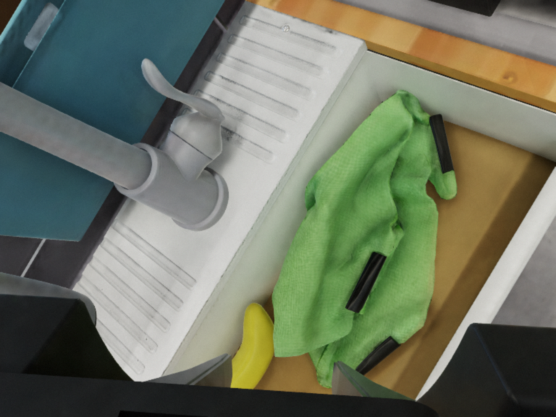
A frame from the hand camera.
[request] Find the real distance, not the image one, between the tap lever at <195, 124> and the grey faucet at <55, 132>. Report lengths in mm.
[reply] 92 mm
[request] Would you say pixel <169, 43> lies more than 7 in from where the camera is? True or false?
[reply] true
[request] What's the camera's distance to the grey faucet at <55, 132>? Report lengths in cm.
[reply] 20.3 cm
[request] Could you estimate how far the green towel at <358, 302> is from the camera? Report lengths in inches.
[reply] 13.0 in
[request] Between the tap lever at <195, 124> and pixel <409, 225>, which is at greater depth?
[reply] pixel <409, 225>
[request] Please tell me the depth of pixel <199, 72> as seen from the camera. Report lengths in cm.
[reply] 36.2 cm
